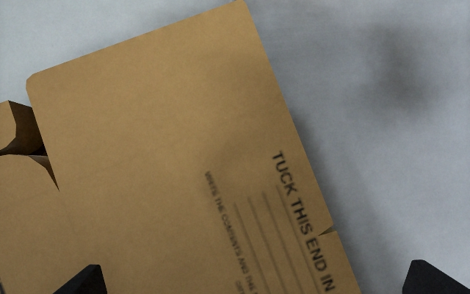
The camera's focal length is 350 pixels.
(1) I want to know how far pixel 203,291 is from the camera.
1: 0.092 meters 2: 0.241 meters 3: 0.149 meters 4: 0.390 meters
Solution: 3: 0.149 meters
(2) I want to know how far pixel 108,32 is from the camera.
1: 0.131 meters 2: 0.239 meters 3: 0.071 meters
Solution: 2: 0.239 meters
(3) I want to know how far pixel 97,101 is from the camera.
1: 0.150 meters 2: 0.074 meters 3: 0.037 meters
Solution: 1: 0.150 meters
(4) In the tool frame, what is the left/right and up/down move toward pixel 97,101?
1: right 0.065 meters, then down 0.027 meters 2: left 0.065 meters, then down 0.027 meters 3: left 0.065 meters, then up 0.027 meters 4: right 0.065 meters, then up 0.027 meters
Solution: 3: left 0.065 meters, then up 0.027 meters
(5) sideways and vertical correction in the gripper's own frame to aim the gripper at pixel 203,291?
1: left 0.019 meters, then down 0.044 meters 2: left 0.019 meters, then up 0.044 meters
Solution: 1: left 0.019 meters, then down 0.044 meters
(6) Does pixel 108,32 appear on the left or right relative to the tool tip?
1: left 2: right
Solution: 1: left
